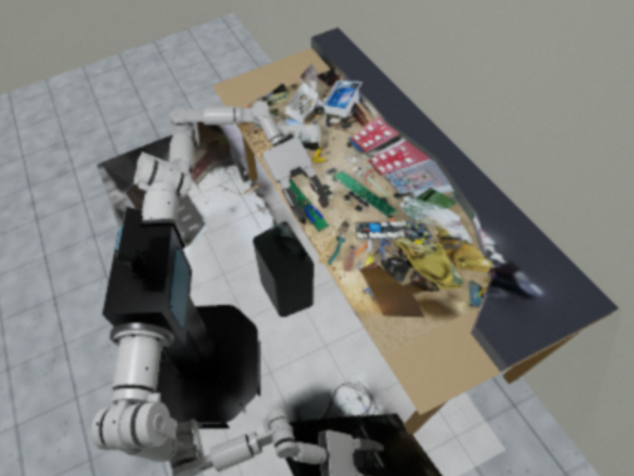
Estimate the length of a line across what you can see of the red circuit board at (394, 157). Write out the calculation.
Real size ≈ 20.2 cm
Edge pixels: (372, 166), (418, 149)
Apparent size = √((418 - 372)² + (166 - 149)²) = 49 px
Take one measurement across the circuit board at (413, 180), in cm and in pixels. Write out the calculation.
Real size ≈ 19.9 cm
Edge pixels: (394, 187), (441, 171)
Apparent size = √((441 - 394)² + (187 - 171)²) = 50 px
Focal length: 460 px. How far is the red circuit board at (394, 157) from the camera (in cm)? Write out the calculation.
Depth = focal length · real size / apparent size = 460 · 20.2 / 49 = 189.6 cm
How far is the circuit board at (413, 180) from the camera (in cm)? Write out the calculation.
Depth = focal length · real size / apparent size = 460 · 19.9 / 50 = 183.1 cm
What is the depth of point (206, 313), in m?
2.135
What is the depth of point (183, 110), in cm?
185.2
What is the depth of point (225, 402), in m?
1.910
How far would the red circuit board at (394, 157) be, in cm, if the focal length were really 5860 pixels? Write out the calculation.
Depth = focal length · real size / apparent size = 5860 · 20.2 / 49 = 2415.8 cm
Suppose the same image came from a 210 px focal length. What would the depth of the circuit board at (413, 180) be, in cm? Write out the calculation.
Depth = focal length · real size / apparent size = 210 · 19.9 / 50 = 83.6 cm
